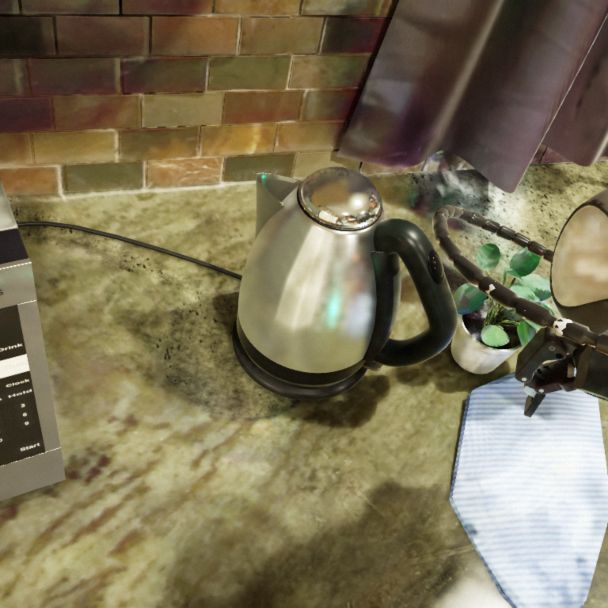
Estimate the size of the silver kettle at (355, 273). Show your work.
Physical size ~ 20.5 cm
Edge pixels: (240, 283), (443, 267)
Size in pixels = sqrt((443 - 240)**2 + (283 - 267)**2) = 204 px
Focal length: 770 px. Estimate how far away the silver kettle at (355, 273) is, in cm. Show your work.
Distance from the camera = focal length * physical size / size in pixels = 770 * 20.5 / 204 = 77.4 cm
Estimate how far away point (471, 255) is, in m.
1.028
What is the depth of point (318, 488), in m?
0.768
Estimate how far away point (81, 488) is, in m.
0.727
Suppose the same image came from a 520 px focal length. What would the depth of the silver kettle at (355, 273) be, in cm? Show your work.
Distance from the camera = focal length * physical size / size in pixels = 520 * 20.5 / 204 = 52.3 cm
